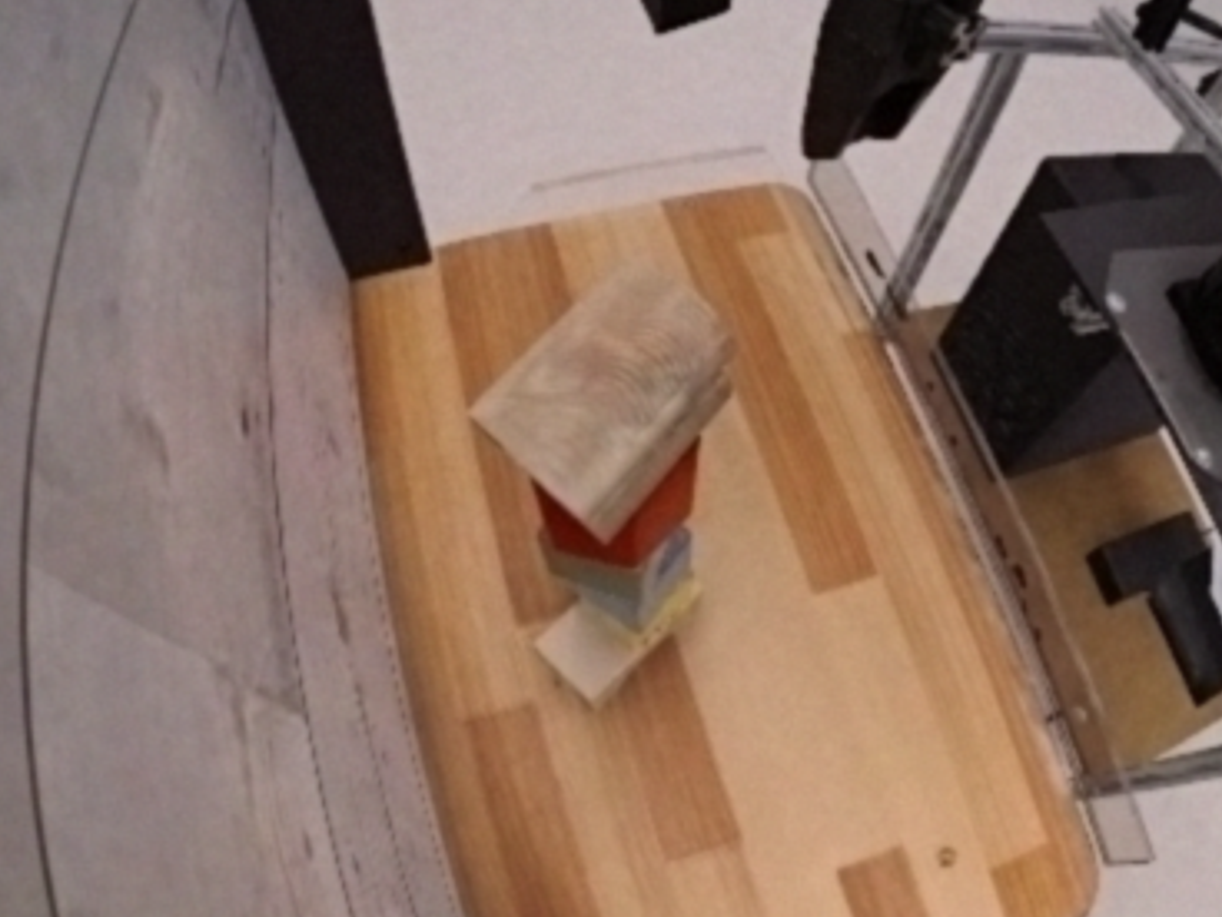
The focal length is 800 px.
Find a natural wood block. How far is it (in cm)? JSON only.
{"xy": [612, 426], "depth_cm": 13.9}
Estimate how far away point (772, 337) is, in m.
0.38
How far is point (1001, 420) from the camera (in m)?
0.72
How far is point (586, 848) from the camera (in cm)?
27.5
